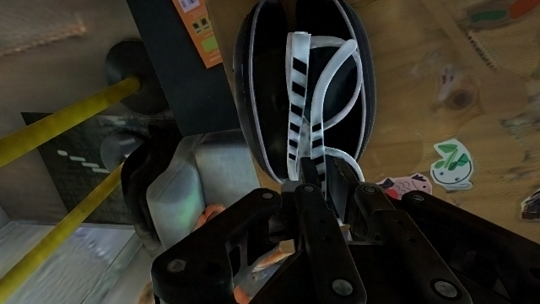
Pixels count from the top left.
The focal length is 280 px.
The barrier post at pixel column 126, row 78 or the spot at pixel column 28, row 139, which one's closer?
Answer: the spot at pixel column 28, row 139
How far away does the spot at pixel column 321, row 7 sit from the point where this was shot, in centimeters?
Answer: 22.4 centimeters
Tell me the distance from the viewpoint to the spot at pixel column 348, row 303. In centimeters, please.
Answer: 6.5 centimeters
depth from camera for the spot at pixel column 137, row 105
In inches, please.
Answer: 52.9 inches
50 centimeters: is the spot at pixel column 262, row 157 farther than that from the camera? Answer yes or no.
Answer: no
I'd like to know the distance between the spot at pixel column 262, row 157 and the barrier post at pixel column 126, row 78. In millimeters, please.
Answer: 1243 millimeters
